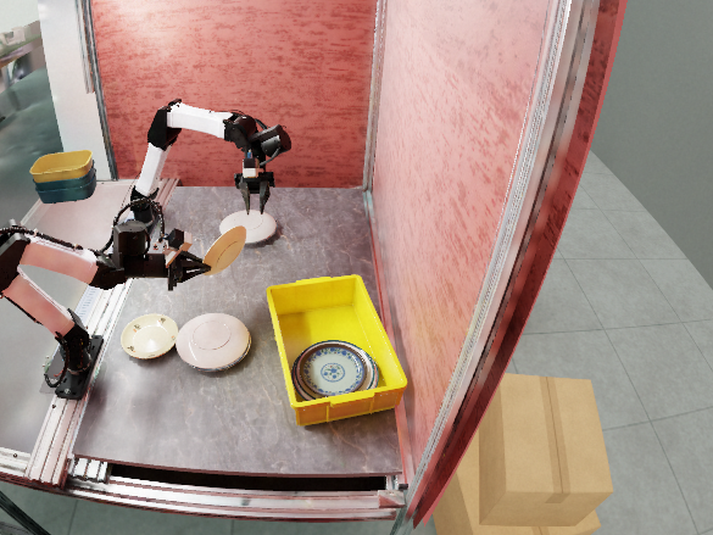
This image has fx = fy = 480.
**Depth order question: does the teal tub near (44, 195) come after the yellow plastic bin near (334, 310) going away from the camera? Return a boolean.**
true

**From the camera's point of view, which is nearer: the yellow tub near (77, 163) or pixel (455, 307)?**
Pixel (455, 307) is the nearer one.

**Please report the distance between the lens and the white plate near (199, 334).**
Maybe 1.10 m.

